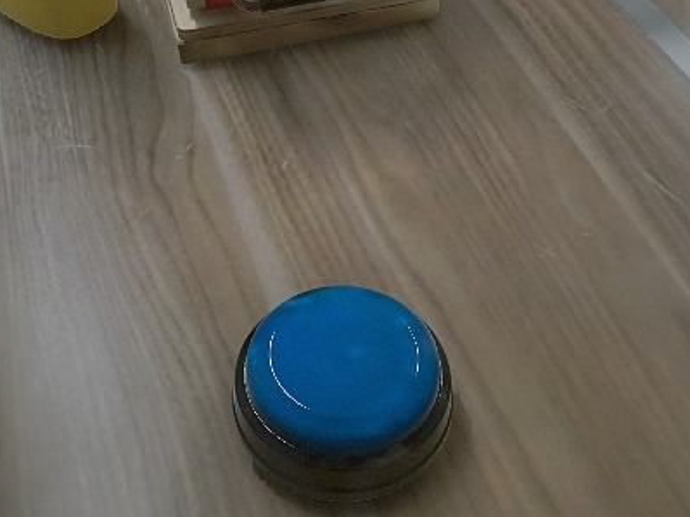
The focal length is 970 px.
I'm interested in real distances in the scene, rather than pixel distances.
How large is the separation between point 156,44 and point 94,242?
15.4 cm

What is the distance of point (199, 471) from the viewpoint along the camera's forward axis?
378 millimetres

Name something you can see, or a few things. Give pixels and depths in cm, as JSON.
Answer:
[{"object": "blue button", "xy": [383, 372], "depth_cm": 35.9}]

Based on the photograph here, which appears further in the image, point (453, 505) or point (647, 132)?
point (647, 132)

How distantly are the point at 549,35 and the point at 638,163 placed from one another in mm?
109

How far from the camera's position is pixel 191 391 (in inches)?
15.80

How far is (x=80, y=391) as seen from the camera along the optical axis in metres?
0.401

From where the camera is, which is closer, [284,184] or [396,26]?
[284,184]

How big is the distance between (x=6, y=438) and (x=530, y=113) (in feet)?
0.999

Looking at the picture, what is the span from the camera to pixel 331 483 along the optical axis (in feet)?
1.164

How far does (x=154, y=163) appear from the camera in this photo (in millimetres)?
491

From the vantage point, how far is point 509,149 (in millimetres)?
495

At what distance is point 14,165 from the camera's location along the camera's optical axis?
491 millimetres

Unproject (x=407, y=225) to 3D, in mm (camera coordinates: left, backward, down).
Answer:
(-29, -462, -16)

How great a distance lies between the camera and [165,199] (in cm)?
47.4

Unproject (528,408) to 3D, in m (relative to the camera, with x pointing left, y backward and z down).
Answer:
(-0.073, -0.396, 0.060)

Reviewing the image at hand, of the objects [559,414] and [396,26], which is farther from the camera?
[396,26]

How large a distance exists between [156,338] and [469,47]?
252mm
